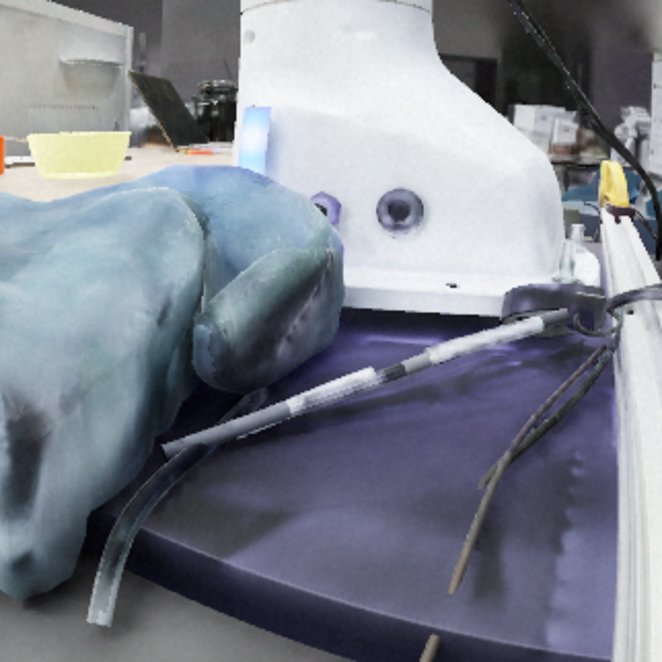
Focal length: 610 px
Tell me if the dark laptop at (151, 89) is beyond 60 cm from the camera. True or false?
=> True
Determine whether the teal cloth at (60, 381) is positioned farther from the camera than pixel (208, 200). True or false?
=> False
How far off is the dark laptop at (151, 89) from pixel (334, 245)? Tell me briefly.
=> The segment joining pixel (334, 245) and the dark laptop at (151, 89) has a length of 123.3 cm.
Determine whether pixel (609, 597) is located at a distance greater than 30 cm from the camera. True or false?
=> False
